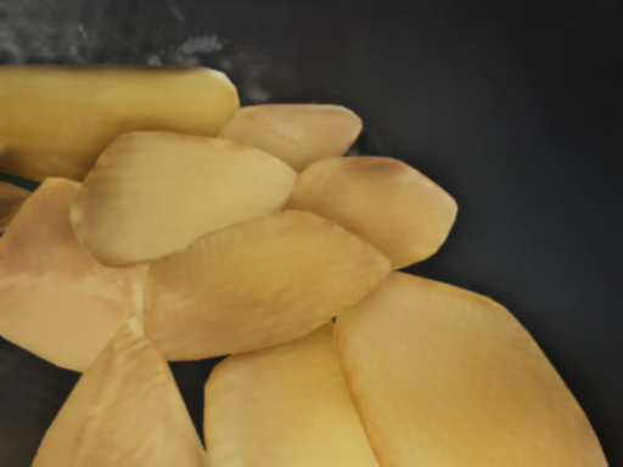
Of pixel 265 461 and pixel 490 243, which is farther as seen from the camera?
pixel 490 243

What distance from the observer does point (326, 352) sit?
0.248 feet

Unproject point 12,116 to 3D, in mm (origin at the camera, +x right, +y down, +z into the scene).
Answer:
(-73, -29, 74)

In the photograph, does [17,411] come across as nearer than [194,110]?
Yes

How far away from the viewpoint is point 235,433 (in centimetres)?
6.4

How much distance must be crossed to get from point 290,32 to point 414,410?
0.109 m

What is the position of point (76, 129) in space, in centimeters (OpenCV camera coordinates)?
(-6.0, -2.7, 7.8)

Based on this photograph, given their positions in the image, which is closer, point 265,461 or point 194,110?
point 265,461

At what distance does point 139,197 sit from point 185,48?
5.2cm

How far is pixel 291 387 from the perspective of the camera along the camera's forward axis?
0.070 m

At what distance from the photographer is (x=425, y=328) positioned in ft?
0.244

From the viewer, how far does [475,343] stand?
0.071 m

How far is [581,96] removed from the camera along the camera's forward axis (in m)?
0.082

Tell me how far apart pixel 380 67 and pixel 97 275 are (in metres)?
0.098

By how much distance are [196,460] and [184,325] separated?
0.027 metres

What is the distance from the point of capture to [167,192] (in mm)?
75

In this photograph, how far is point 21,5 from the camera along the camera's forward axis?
7.9 cm
